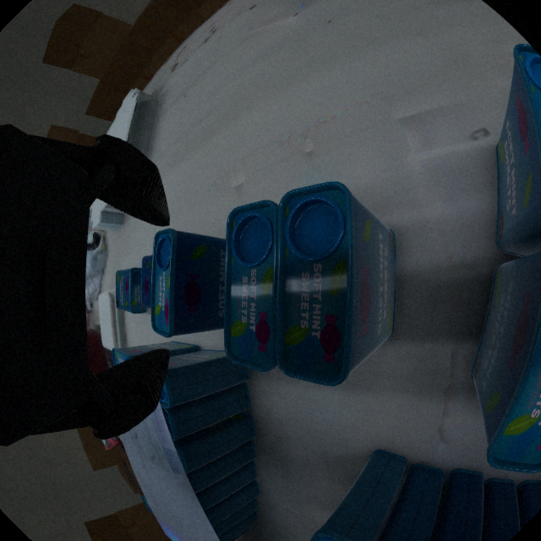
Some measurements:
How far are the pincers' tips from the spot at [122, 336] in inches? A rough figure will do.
18 inches
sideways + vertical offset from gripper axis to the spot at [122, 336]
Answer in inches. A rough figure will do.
left by 12 inches and down by 5 inches
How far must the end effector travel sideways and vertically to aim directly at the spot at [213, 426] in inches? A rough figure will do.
right by 1 inch and down by 6 inches
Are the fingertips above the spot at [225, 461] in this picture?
yes
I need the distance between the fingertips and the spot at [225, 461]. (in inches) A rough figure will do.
8 inches
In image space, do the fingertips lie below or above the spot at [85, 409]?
above
